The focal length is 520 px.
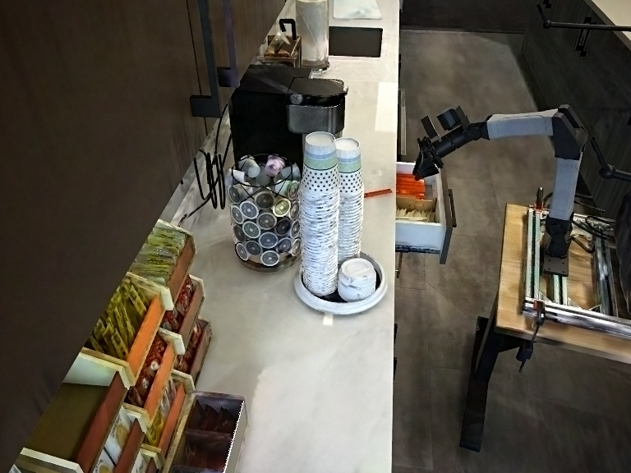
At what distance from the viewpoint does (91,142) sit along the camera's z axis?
0.445 meters

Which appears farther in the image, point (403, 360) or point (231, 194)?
point (403, 360)

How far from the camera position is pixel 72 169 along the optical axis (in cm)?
42.0

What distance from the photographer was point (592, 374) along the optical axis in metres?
2.187

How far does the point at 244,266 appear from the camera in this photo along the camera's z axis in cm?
143.5

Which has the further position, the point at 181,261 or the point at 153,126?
the point at 181,261

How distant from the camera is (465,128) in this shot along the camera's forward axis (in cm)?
155.8

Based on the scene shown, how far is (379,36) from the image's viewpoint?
2917 millimetres

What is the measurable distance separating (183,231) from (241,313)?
33.8 centimetres

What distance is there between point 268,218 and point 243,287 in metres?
0.206

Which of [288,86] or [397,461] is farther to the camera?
[397,461]

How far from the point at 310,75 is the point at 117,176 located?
1241mm

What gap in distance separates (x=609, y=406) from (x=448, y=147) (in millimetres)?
1299

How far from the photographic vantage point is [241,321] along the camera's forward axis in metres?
1.282

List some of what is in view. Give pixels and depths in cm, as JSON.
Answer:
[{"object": "dark compartment box", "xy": [222, 445], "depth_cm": 93.0}]

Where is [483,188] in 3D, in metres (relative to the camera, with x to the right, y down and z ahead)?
(1.041, -0.298, 3.252)

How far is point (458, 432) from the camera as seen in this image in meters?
1.989

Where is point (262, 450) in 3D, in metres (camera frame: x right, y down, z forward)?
(-0.104, 0.418, 1.025)
